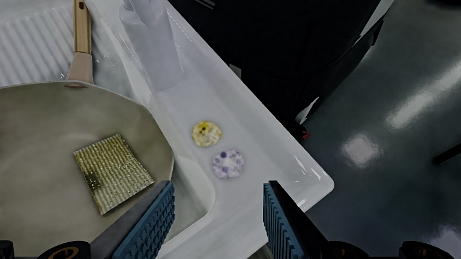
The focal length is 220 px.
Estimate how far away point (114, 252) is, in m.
0.063
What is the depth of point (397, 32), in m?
1.088
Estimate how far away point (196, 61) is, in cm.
33.1
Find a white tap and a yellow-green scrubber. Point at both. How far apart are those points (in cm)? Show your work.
White tap: pixel (162, 51), depth ≈ 26.6 cm
Yellow-green scrubber: pixel (105, 168), depth ≈ 39.4 cm
Gap across the image ≈ 21.9 cm
Depth gap = 39.4 − 26.6 = 12.8 cm
Total distance = √(gap across the image² + depth gap²) = √(21.9² + 12.8²) = 25.4 cm
